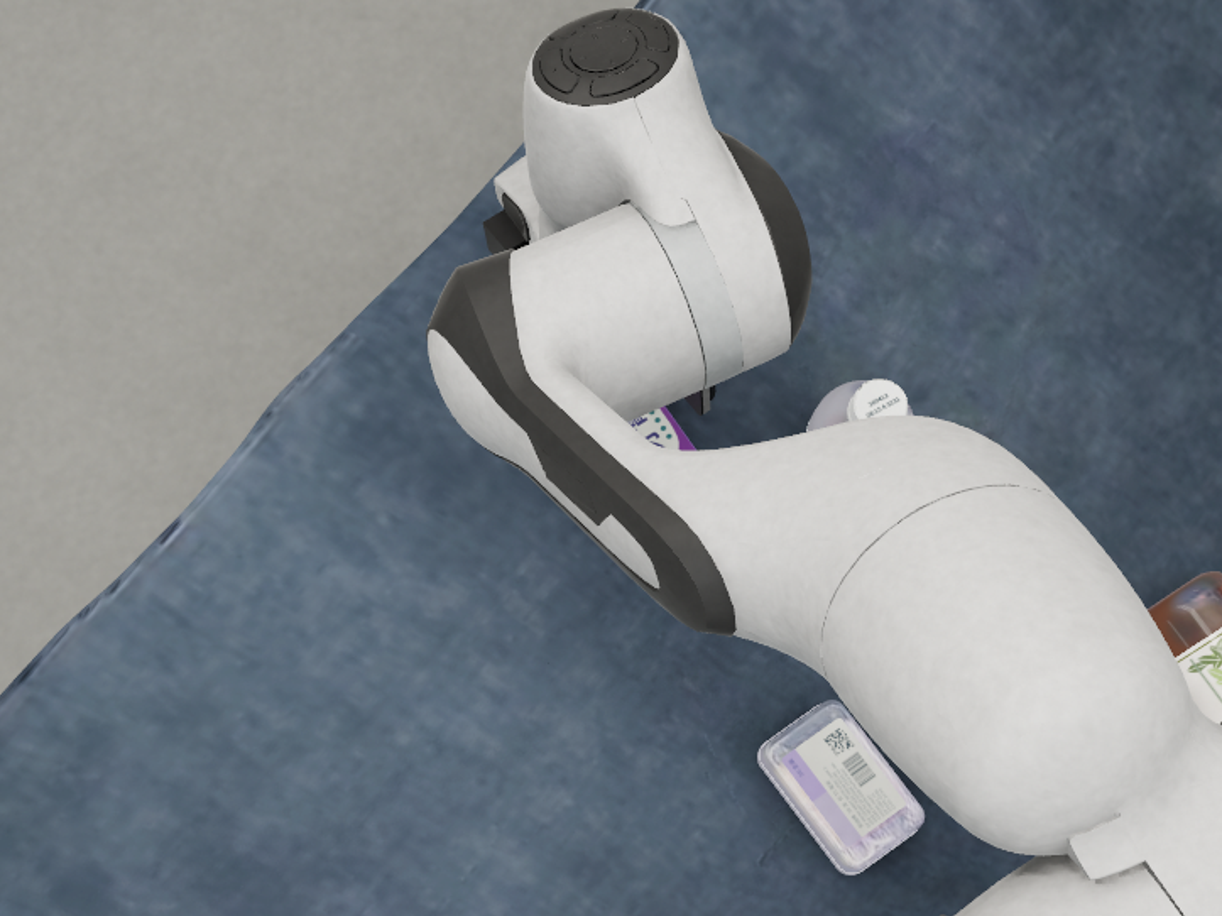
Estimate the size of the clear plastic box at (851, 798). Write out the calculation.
Physical size ≈ 9.4 cm
Edges: (794, 722), (890, 849)
Apparent size = √((890 - 794)² + (849 - 722)²) = 159 px
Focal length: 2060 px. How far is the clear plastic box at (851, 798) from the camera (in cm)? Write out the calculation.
Distance from the camera = focal length · physical size / apparent size = 2060 · 9.4 / 159 = 121.8 cm
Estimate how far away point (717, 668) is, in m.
1.284
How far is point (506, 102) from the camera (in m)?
2.188
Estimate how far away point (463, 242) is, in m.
1.354
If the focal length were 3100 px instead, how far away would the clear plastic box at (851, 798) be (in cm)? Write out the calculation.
Distance from the camera = focal length · physical size / apparent size = 3100 · 9.4 / 159 = 183.3 cm
